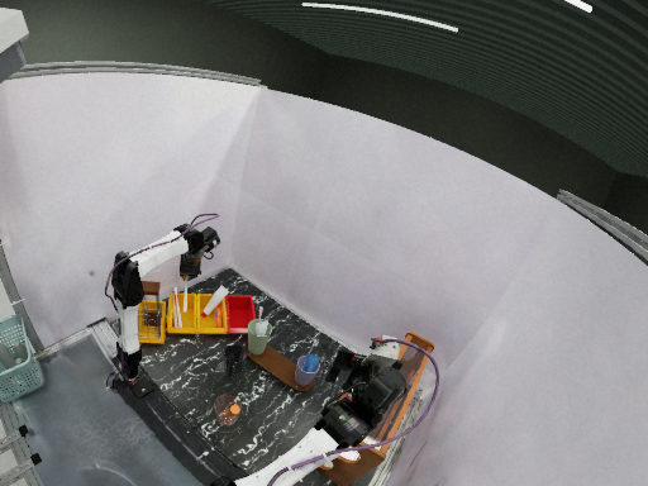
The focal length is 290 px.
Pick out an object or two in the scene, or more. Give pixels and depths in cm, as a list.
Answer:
- red bin (239,308): 123.4 cm
- brown wooden tray (277,367): 99.6 cm
- green cup (257,343): 97.3 cm

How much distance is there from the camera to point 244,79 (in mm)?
1033

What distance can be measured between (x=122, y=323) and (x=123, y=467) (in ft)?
1.458

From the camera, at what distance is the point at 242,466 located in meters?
0.649

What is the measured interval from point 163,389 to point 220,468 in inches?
13.19

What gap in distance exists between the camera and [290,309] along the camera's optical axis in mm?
1361

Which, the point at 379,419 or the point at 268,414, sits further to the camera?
the point at 268,414

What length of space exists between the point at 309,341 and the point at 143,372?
27.47 inches

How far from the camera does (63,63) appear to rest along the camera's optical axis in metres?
0.432

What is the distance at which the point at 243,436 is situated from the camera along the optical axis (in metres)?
0.742

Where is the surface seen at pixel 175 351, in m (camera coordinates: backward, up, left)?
(-0.935, -0.410, 0.563)

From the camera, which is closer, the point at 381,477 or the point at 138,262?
the point at 138,262

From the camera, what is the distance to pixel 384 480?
2.423 feet

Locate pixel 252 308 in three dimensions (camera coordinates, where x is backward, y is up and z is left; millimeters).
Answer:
(-1165, -275, 301)

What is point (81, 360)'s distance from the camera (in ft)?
2.362

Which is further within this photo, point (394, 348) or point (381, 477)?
point (381, 477)

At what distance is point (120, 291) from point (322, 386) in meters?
0.776

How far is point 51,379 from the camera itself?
0.593 metres
